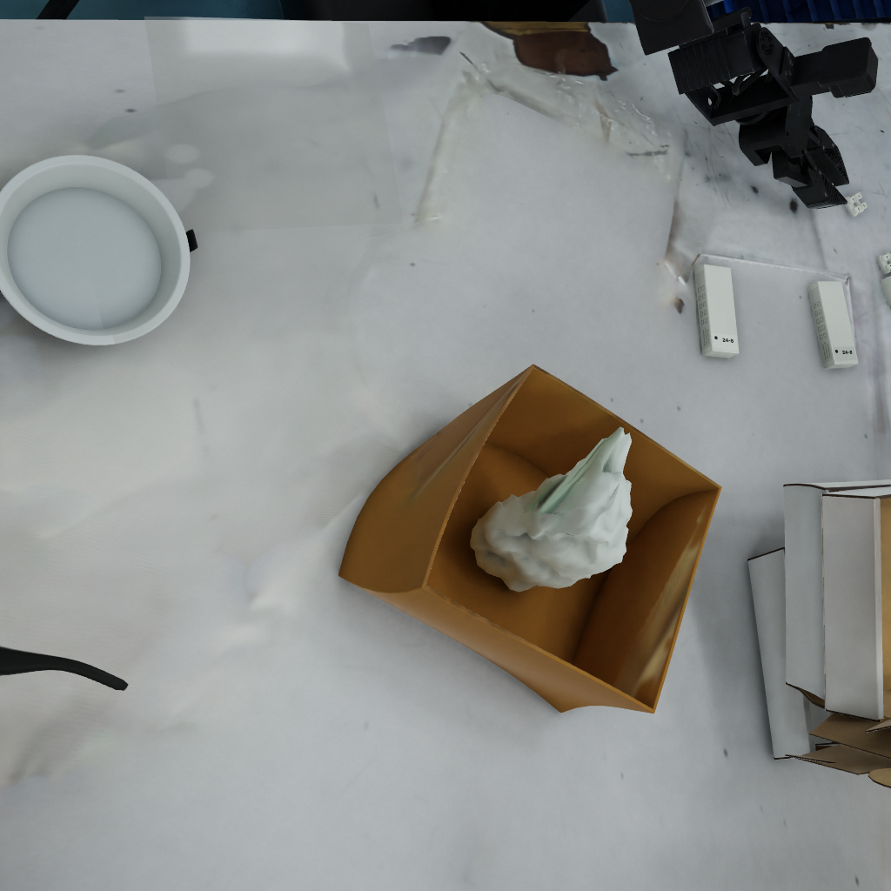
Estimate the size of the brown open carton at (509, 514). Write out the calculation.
True span ≈ 27.9 cm
Endpoints: (409, 453), (682, 620)
Span in the image = √((682 - 409)² + (620 - 453)²) = 320 px
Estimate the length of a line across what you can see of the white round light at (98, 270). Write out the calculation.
True span ≈ 16.1 cm
Endpoints: (98, 157), (98, 345)
Span in the image = 345 - 157 = 188 px
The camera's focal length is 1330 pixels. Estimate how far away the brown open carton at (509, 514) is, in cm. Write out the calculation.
Distance = focal length × true span / span in the image = 1330 × 27.9 / 320 = 116.0 cm
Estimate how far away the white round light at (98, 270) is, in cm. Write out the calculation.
Distance = focal length × true span / span in the image = 1330 × 16.1 / 188 = 113.9 cm
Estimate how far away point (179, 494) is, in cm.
112.1
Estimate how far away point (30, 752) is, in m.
1.025
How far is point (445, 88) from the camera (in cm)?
133.1
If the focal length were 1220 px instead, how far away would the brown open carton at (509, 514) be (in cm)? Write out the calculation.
Distance = focal length × true span / span in the image = 1220 × 27.9 / 320 = 106.4 cm
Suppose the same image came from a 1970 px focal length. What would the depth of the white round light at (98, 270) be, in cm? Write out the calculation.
Distance = focal length × true span / span in the image = 1970 × 16.1 / 188 = 168.7 cm
